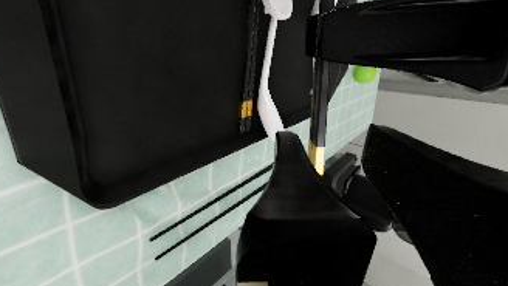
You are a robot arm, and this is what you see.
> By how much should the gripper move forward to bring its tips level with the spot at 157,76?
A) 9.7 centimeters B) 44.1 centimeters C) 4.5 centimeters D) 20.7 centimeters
A
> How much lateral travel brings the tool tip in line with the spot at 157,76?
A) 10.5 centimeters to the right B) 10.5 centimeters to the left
B
